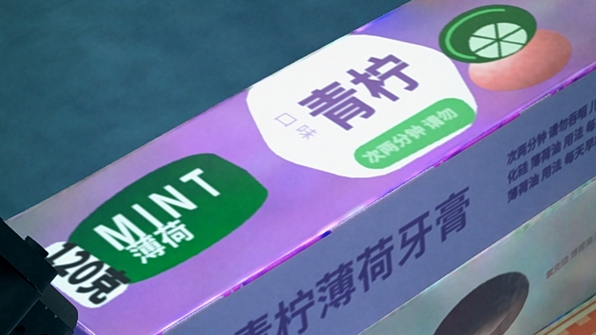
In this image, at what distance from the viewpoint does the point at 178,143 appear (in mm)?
576

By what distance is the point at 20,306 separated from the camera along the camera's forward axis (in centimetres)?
40.6

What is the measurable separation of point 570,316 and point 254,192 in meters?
0.126

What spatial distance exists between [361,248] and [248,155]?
3.7 cm

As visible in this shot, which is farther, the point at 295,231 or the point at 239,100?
the point at 239,100

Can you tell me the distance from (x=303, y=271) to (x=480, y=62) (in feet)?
0.283

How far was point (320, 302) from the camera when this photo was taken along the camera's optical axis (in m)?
0.562

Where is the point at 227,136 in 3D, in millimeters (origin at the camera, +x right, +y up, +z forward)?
(-17, 8, 579)

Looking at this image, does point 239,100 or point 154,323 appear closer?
point 154,323

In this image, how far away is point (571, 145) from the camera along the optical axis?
611mm

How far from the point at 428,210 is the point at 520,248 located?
0.047 m

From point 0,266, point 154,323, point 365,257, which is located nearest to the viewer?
point 0,266

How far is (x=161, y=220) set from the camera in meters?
0.554

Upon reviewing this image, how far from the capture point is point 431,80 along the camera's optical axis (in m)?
0.597

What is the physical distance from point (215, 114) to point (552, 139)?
0.088 metres

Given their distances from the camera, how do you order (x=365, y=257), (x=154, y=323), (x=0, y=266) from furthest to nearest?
(x=365, y=257) → (x=154, y=323) → (x=0, y=266)

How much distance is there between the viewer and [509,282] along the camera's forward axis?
618mm

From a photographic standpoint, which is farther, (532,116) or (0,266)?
(532,116)

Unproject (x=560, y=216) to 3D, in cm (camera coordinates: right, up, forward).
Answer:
(7.0, -1.3, 62.2)

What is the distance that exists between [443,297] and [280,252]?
0.069m

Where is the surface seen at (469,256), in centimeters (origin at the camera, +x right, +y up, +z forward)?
(4.4, -2.3, 60.0)

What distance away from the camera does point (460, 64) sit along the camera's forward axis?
603mm

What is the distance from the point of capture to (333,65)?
60.2 cm
